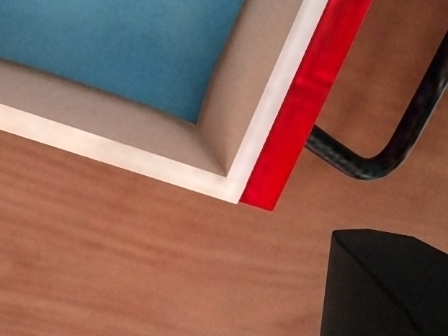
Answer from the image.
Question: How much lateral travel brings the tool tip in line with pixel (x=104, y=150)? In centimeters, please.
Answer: left by 1.3cm

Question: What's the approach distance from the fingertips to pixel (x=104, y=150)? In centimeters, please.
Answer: approximately 4.0cm

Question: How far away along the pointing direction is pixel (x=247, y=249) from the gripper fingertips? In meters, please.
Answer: approximately 0.134m

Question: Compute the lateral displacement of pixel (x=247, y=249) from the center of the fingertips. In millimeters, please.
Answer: right by 35mm

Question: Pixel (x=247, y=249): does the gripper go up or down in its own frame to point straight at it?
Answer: down

